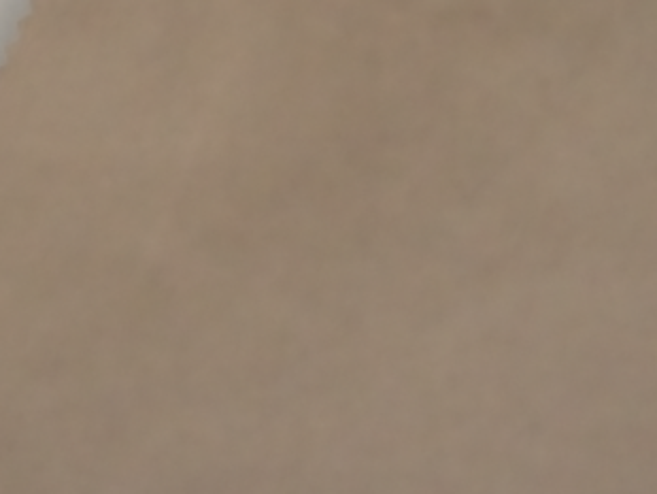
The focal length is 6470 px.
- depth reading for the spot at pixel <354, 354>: 628 millimetres
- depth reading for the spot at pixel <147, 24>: 653 millimetres
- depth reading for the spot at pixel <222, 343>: 634 millimetres
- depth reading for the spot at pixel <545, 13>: 636 millimetres
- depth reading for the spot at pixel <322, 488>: 624 millimetres
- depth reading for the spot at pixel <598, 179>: 626 millimetres
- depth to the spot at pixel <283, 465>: 626 millimetres
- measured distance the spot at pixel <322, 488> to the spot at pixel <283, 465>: 5 millimetres
